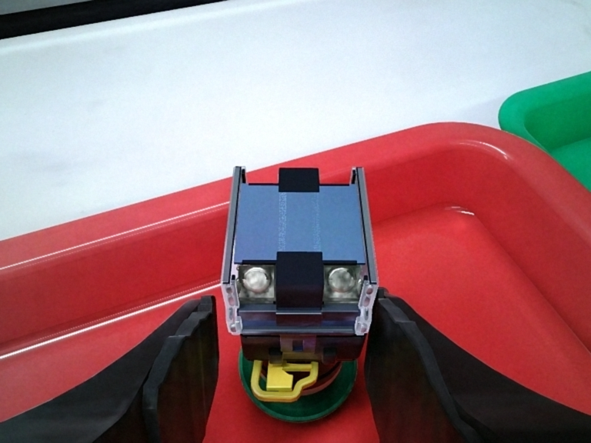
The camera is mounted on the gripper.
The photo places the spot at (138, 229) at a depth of 15.4 cm.
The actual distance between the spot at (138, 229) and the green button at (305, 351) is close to 7.8 cm.
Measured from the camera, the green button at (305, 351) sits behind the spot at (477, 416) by 4.4 cm.
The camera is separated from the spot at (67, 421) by 6.1 cm.
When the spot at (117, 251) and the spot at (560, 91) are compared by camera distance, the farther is the spot at (560, 91).
